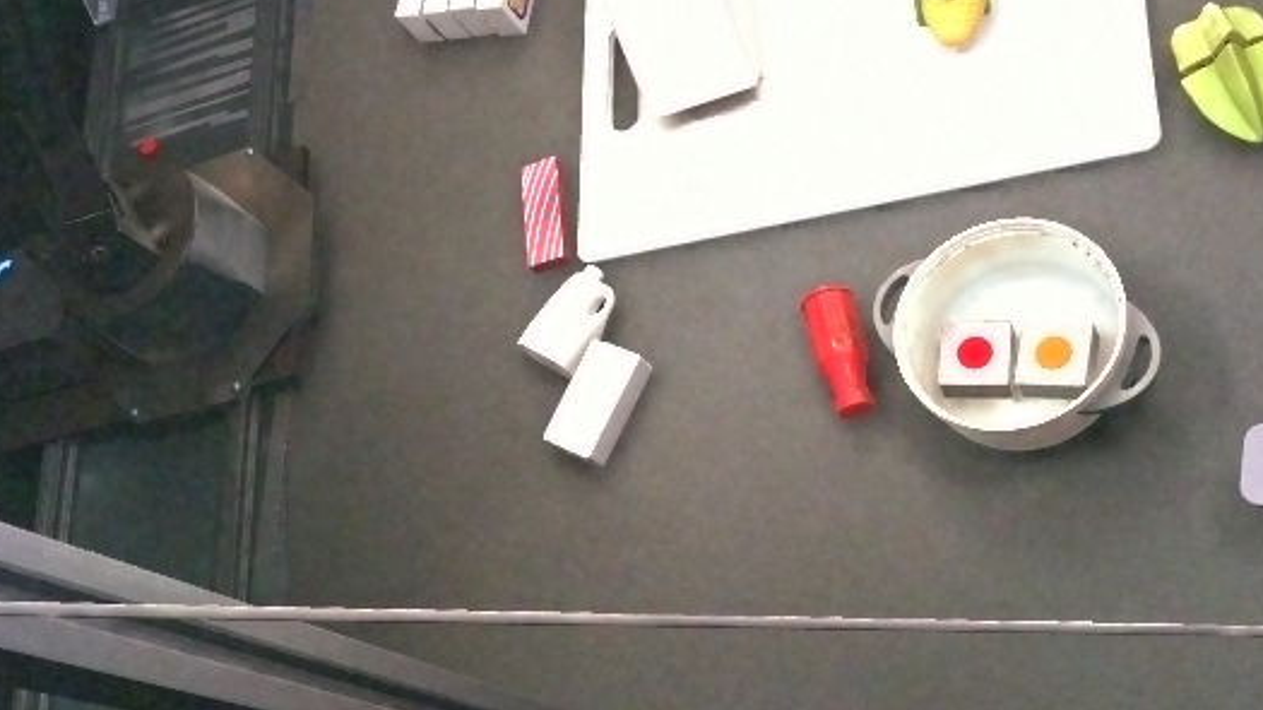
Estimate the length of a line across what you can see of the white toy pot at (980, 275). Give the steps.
True span ≈ 11.6 cm
Opposite edges: (914, 394), (1118, 276)
Span in the image = √((1118 - 914)² + (394 - 276)²) = 236 px
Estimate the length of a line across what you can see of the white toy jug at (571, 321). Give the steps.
True span ≈ 6.8 cm
Opposite edges: (542, 363), (603, 277)
Span in the image = √((603 - 542)² + (363 - 277)²) = 105 px
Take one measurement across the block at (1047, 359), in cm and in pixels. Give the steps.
True span ≈ 4.0 cm
Opposite edges: (1017, 359), (1097, 359)
Span in the image = 1097 - 1017 = 80 px
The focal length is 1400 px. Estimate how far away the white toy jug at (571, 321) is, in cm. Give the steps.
Depth = focal length × true span / span in the image = 1400 × 6.8 / 105 = 90.7 cm
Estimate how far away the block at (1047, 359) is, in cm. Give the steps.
Depth = focal length × true span / span in the image = 1400 × 4.0 / 80 = 70.0 cm
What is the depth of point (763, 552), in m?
0.787
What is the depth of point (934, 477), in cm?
75.9
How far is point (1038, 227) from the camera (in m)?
0.720
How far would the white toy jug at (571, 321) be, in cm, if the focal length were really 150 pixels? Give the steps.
Depth = focal length × true span / span in the image = 150 × 6.8 / 105 = 9.7 cm
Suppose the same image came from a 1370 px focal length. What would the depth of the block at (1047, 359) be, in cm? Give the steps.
Depth = focal length × true span / span in the image = 1370 × 4.0 / 80 = 68.5 cm
